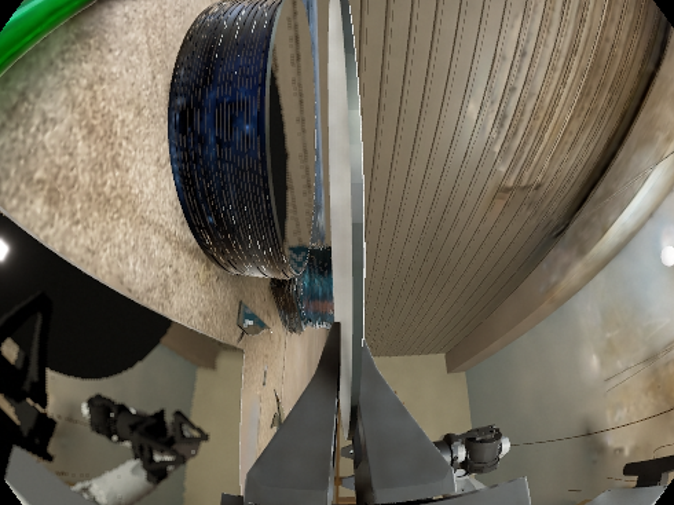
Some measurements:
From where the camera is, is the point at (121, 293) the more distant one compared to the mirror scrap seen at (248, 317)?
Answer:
no
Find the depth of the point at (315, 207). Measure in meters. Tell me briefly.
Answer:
The scene depth at the point at (315, 207) is 0.824 meters.
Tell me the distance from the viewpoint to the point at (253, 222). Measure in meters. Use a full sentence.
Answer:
From where the picture was taken, the point at (253, 222) is about 0.180 meters away.
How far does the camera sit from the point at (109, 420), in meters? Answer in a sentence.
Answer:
The camera's distance to the point at (109, 420) comes out to 0.082 meters.
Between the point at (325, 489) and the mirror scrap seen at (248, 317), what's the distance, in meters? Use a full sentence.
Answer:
The 3D distance between the point at (325, 489) and the mirror scrap seen at (248, 317) comes to 0.283 meters.
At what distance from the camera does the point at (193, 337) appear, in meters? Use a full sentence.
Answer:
The distance between the lens and the point at (193, 337) is 0.178 meters.
